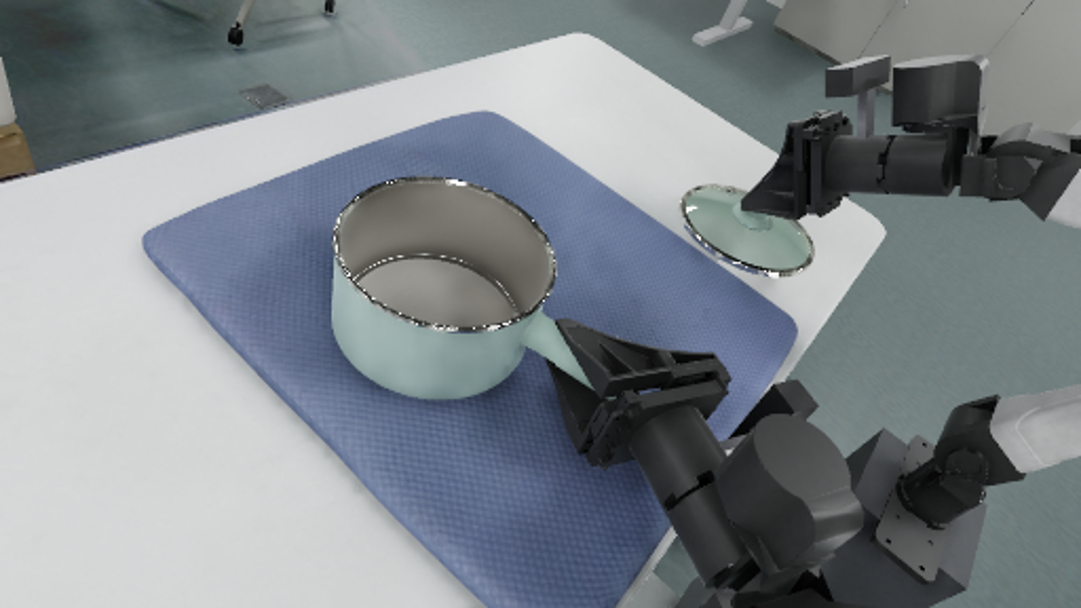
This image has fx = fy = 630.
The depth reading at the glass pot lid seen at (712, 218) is 29 inches.
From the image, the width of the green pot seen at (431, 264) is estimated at 7 inches.
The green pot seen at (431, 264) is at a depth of 23 inches.
